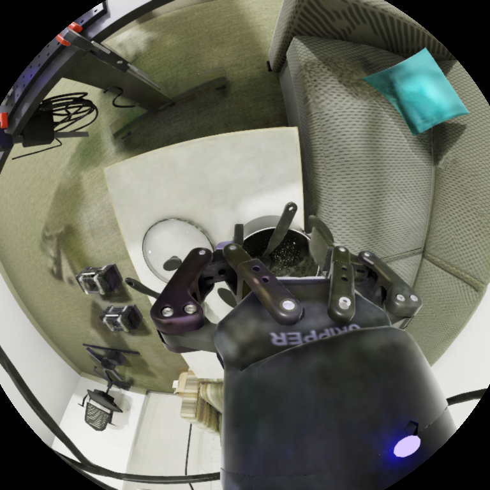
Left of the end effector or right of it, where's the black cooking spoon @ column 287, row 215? right
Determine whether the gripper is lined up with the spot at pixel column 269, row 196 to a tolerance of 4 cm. no
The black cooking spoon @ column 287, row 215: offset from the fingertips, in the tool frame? 5.7 cm to the right; 6.1 cm down; 19.8 cm forward
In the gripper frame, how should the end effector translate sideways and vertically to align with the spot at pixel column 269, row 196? 3.9 cm to the right; 6.1 cm down
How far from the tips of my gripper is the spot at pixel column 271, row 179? approximately 34.1 cm
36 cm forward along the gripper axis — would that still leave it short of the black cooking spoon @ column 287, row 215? no
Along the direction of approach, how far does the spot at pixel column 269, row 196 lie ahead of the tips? approximately 33.5 cm
